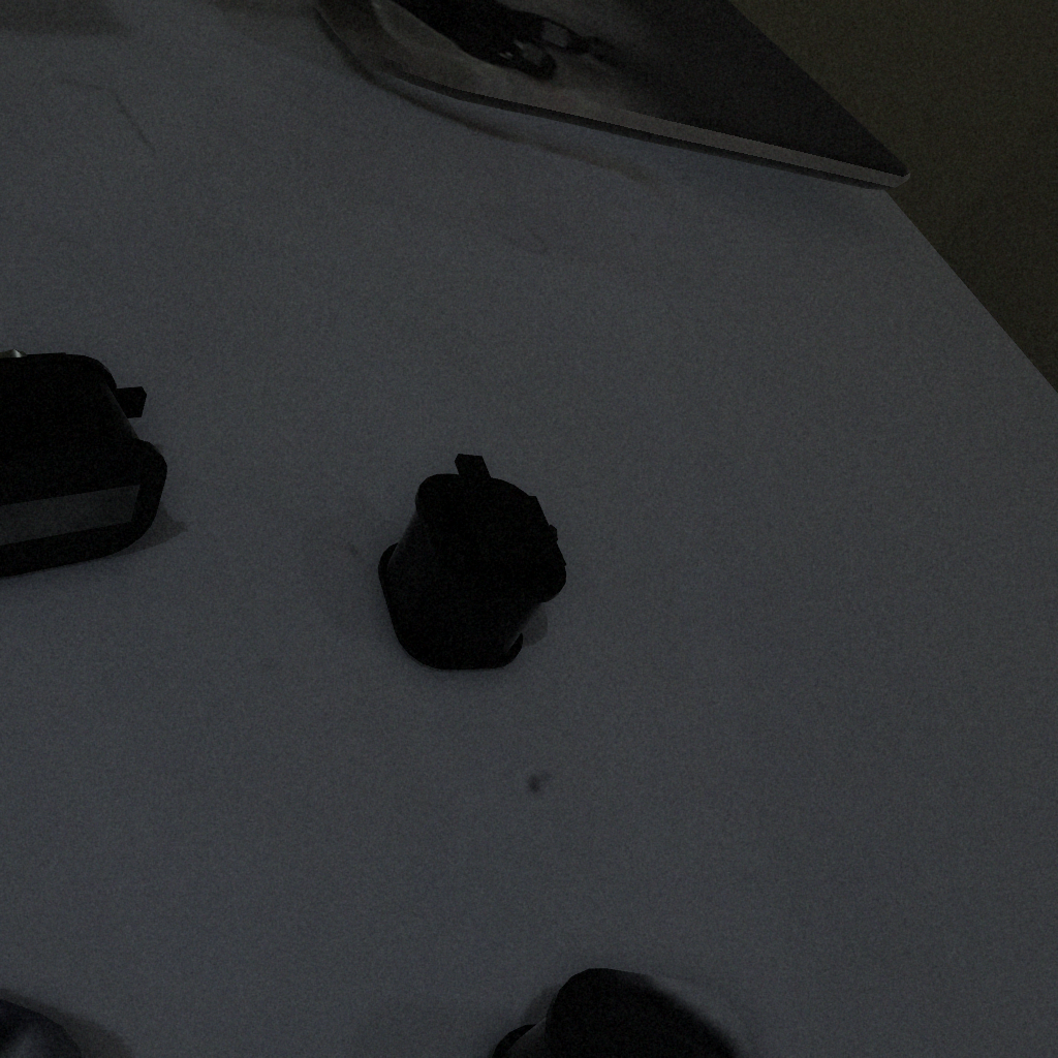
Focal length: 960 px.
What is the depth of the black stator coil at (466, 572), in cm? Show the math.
Real size ~ 3.5 cm
Edge pixels: (410, 655), (522, 490)
Size in the image = sqrt((522 - 410)**2 + (655 - 490)**2) = 199 px
Distance = focal length * real size / size in the image = 960 * 3.5 / 199 = 16.9 cm
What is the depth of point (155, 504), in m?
0.150
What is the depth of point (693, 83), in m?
0.412
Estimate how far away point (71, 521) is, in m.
0.141
